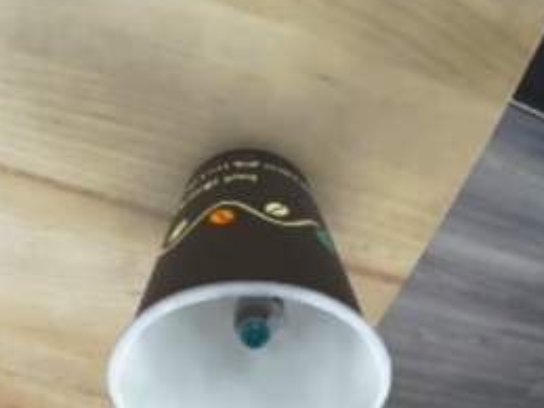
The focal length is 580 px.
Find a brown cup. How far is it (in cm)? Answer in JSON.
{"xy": [154, 388], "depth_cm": 20.1}
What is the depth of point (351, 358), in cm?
20.3
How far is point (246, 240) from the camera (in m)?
0.18
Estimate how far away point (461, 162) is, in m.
0.25
